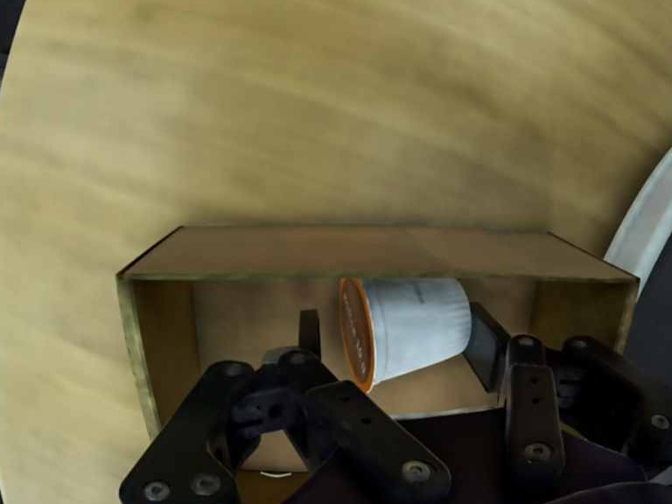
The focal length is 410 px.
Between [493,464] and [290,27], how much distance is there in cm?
16.8

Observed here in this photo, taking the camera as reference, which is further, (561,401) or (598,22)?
(598,22)

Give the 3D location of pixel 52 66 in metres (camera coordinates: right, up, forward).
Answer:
(-0.134, 0.089, 0.149)

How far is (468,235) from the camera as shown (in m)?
0.163

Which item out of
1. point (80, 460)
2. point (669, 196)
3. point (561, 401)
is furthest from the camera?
point (80, 460)

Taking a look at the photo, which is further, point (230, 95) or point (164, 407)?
point (230, 95)

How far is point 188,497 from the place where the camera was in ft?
0.212

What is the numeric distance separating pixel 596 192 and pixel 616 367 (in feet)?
0.382

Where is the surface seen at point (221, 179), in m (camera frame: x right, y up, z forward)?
(-0.049, 0.031, 0.170)

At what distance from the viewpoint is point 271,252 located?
0.132 m

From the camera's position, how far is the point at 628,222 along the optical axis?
0.171 m

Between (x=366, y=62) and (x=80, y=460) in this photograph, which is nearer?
(x=366, y=62)

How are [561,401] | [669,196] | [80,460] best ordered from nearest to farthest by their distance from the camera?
[561,401] → [669,196] → [80,460]

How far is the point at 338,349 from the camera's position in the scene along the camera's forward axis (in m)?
0.191

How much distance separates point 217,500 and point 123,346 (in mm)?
152

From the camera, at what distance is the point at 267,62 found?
0.519 feet

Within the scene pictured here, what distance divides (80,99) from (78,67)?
0.61 inches

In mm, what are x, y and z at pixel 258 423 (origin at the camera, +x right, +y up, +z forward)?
(-22, -50, 112)

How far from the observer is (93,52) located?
150mm

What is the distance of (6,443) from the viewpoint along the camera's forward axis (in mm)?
208

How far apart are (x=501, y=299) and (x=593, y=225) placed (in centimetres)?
6.5

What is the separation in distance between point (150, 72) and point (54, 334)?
14.9 centimetres

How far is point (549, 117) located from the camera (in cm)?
17.1
